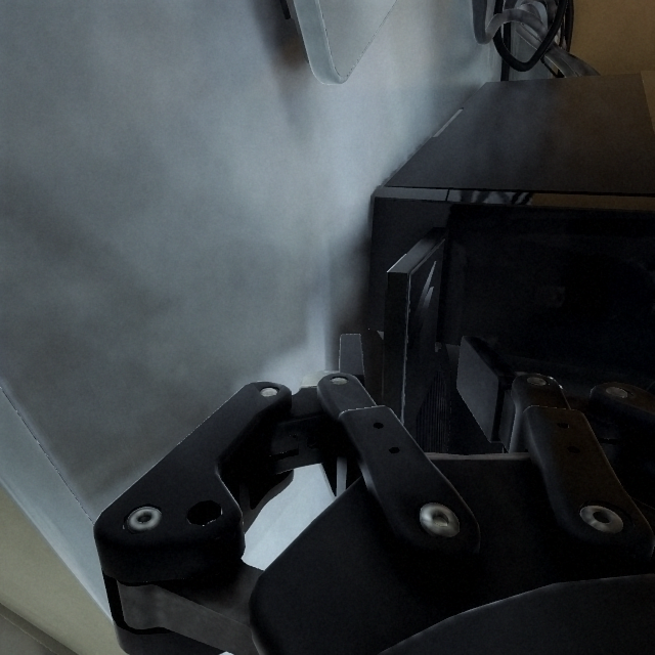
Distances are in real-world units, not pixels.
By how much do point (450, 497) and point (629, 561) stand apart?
25 millimetres

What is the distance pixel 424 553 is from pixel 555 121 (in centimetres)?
31.0

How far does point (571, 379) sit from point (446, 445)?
0.098 meters

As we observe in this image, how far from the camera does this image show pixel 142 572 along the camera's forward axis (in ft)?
0.242

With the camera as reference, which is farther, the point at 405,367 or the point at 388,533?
the point at 405,367

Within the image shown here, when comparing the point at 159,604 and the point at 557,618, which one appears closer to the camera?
the point at 557,618

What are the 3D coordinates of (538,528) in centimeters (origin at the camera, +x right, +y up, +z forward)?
(3.6, -3.4, 7.9)

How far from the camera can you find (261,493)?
115 mm

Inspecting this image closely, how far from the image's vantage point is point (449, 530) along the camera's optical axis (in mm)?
69

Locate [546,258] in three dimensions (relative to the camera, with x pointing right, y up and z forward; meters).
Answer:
(0.093, 0.029, 0.199)

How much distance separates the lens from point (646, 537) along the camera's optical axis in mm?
67

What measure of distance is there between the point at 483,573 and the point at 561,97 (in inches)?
14.83

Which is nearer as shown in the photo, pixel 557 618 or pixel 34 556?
pixel 557 618

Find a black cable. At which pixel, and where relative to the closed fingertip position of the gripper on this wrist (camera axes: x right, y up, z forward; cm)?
[516, 64], offset (14.3, 25.0, 25.4)

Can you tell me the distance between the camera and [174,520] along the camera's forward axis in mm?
77

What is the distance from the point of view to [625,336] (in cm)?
19.3

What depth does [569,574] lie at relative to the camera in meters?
0.070

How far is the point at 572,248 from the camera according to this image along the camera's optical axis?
0.194 meters
